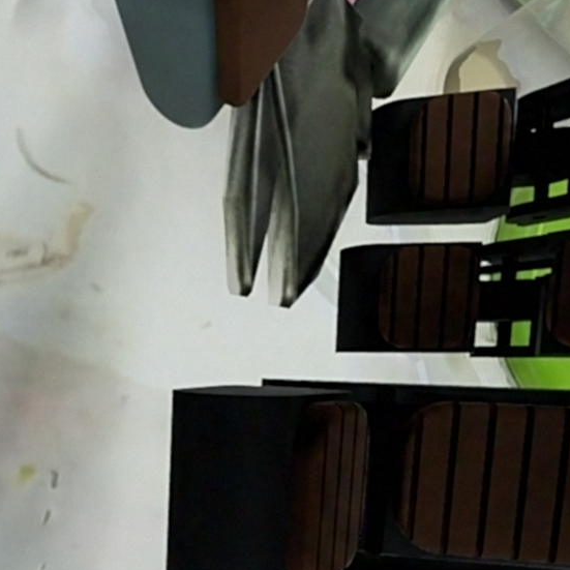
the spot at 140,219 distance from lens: 211mm
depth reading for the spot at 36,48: 198mm
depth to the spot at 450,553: 62mm
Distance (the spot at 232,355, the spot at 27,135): 111mm
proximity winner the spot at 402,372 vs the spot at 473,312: the spot at 473,312
